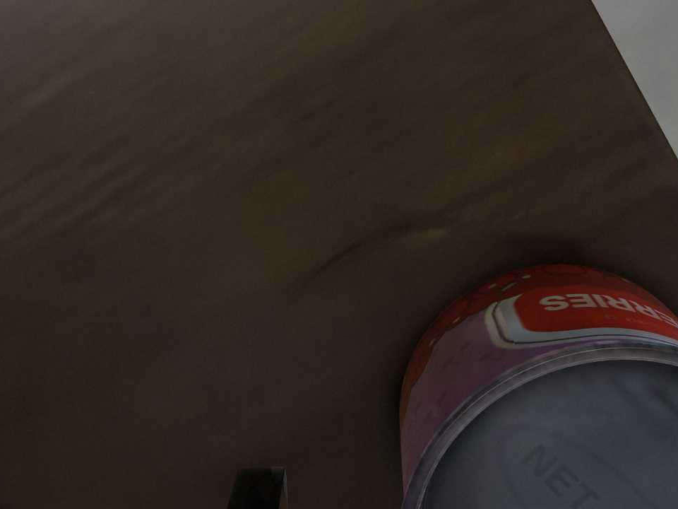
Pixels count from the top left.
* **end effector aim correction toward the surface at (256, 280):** 5.3 centimeters left; 2.1 centimeters up.
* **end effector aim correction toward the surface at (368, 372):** 3.0 centimeters left; 0.2 centimeters up.
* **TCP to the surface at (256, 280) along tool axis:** 4.8 centimeters.
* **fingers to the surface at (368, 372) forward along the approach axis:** 4.8 centimeters.
